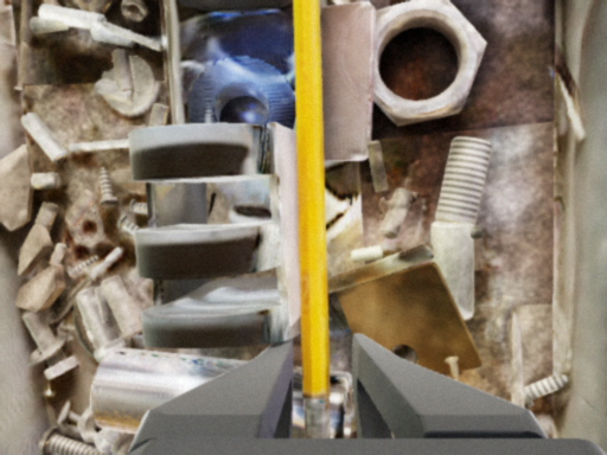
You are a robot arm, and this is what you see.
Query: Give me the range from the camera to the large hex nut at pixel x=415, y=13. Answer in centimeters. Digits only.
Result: 16.1
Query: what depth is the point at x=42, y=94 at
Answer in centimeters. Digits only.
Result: 20.3
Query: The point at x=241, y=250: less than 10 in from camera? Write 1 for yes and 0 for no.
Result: 1
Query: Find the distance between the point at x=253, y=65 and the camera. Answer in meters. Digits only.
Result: 0.169
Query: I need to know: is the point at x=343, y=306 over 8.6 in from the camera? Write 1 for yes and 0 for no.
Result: 0
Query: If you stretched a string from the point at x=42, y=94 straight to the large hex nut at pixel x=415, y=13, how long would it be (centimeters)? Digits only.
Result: 14.3
